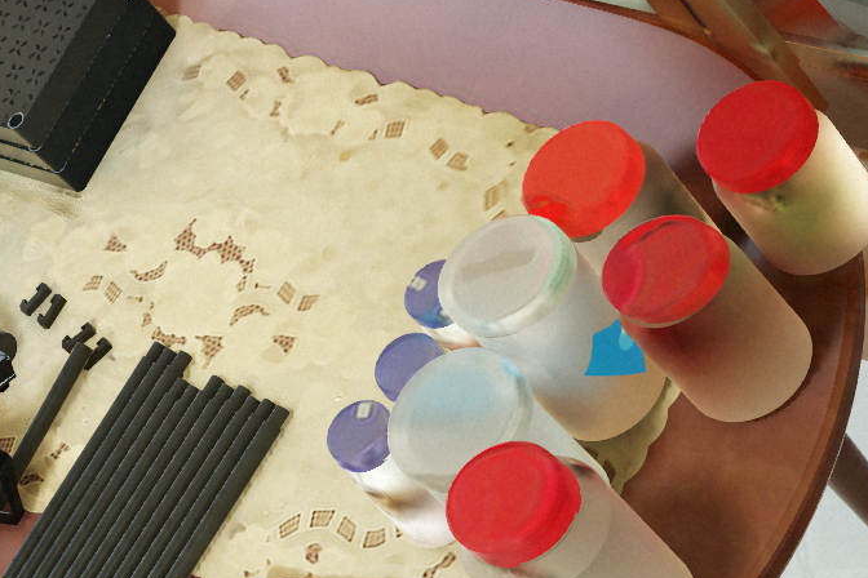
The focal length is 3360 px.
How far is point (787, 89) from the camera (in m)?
2.565
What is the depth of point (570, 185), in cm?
260.4
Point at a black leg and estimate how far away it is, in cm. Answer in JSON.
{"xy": [74, 360], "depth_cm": 299.1}
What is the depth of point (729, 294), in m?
2.497
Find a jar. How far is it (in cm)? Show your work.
Position in the image: (771, 350)
Edge pixels: (671, 380), (776, 290)
Apparent size = √((776 - 671)² + (380 - 290)²) = 138 px
Physical size ≈ 10.5 cm
Depth = focal length × physical size / apparent size = 3360 × 10.5 / 138 = 255.7 cm
